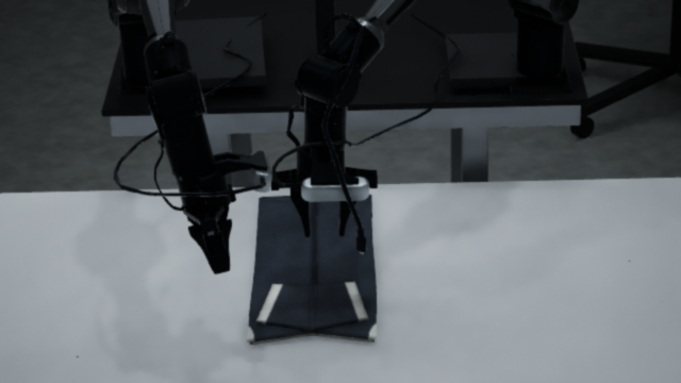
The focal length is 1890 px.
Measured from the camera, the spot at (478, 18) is 3.15 metres away.
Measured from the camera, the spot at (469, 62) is 2.94 metres away.
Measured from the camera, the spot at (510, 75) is 2.89 metres away.
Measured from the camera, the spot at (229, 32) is 3.04 metres away.
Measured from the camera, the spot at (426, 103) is 2.87 metres away.
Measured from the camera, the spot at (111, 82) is 2.97 metres away.
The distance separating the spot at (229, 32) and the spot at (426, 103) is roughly 0.37 metres.
